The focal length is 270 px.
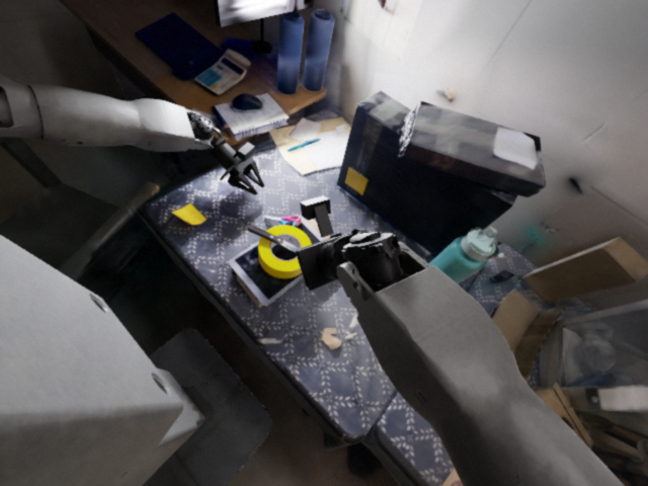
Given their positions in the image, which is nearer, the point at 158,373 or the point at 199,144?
the point at 158,373

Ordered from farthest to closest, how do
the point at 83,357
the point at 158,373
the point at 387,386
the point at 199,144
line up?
1. the point at 199,144
2. the point at 387,386
3. the point at 158,373
4. the point at 83,357

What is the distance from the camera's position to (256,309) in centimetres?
68.7

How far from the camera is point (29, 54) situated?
1.46 m

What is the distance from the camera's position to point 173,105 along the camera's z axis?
2.147ft

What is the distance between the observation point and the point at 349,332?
2.299 feet

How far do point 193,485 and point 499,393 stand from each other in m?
1.01

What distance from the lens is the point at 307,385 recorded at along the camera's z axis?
2.041ft

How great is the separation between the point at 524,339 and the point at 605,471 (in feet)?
2.22

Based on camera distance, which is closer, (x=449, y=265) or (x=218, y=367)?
(x=449, y=265)

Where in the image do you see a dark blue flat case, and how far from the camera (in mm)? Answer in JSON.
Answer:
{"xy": [188, 42], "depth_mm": 1057}

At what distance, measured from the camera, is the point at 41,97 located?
0.47 meters

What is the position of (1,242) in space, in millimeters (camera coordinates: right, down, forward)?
(-239, 0, 200)

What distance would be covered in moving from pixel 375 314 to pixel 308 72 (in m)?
1.03

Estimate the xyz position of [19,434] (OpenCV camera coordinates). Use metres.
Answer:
(-0.112, 0.070, 0.099)

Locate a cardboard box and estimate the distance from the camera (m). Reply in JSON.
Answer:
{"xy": [610, 270], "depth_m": 0.677}

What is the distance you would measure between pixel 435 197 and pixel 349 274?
0.51 m

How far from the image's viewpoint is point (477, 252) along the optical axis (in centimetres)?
60.3

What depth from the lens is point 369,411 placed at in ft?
2.02

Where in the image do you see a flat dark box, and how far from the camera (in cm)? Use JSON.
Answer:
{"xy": [491, 154], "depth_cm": 58.5}
